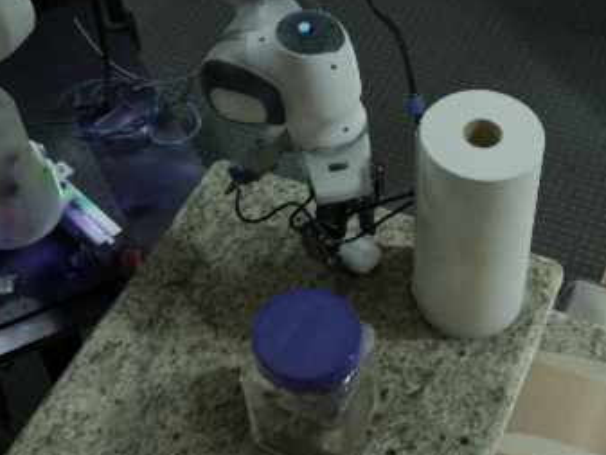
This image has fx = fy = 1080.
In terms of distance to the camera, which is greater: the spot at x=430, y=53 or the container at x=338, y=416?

The spot at x=430, y=53

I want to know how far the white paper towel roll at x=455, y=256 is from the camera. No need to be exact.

117 centimetres

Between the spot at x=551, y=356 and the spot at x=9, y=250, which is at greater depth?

The spot at x=9, y=250

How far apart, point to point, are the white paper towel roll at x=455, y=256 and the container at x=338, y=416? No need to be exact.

22 centimetres

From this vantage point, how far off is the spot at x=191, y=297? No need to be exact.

135 centimetres

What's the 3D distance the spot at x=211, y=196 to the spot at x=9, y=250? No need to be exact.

42 centimetres

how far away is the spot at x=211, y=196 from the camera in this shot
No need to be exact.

146 centimetres

